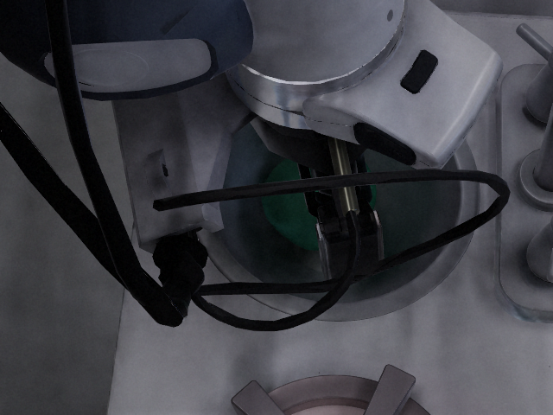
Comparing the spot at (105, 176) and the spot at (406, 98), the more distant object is the spot at (105, 176).
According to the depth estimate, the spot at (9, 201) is 135.8 centimetres from the camera.
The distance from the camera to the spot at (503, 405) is 81.5 centimetres.
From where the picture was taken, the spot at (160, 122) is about 72.6 centimetres away.
